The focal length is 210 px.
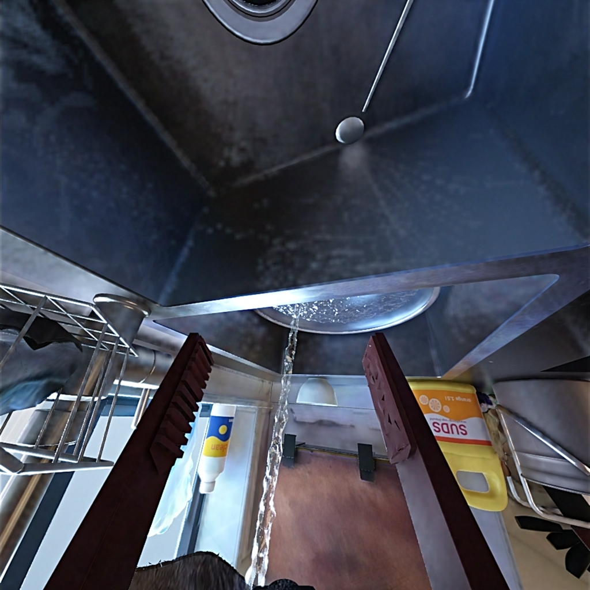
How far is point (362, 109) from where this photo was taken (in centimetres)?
21.2

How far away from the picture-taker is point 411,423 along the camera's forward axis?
6.7cm

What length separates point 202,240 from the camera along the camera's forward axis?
257 mm

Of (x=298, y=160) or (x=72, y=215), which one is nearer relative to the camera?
(x=72, y=215)

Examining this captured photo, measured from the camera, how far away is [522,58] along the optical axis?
0.135 meters

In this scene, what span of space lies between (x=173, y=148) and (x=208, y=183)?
53 millimetres

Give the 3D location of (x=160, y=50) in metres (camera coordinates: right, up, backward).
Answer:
(-0.121, 0.220, -0.186)

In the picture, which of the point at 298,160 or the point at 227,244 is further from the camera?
the point at 298,160

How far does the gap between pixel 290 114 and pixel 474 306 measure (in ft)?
0.989

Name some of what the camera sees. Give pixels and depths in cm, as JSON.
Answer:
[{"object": "steel spoon", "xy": [350, 133], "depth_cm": 22.4}, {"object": "small white bowl", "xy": [317, 387], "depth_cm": 53.9}, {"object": "wire caddy", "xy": [42, 423], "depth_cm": 15.4}, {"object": "white bottle", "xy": [219, 426], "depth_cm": 55.6}]

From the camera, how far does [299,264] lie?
0.176 m

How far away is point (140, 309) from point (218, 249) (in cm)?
10.1

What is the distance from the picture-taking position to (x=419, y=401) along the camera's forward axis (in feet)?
1.525

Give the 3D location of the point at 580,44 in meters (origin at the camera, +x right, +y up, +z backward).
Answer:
(0.140, 0.123, -0.101)

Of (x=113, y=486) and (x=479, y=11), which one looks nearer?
(x=113, y=486)

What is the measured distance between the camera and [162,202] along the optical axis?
0.235 metres

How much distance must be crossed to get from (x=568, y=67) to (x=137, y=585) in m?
0.460

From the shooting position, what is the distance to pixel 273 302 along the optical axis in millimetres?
189
